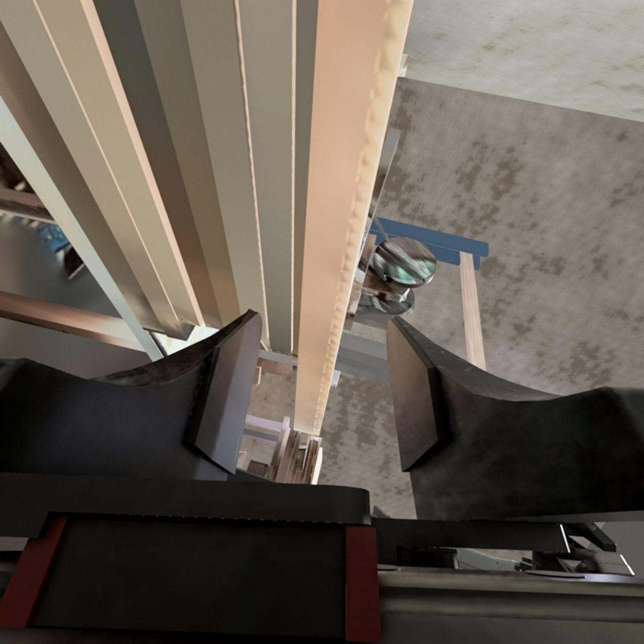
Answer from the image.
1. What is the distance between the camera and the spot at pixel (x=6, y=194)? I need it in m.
0.468 metres
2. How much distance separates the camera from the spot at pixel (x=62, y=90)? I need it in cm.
11.0 centimetres
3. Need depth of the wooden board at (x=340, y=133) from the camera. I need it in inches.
2.6 inches
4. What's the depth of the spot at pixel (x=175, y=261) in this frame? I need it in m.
0.166 metres
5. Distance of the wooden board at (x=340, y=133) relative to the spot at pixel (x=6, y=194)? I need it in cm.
62.6 centimetres
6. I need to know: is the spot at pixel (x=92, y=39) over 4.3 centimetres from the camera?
yes
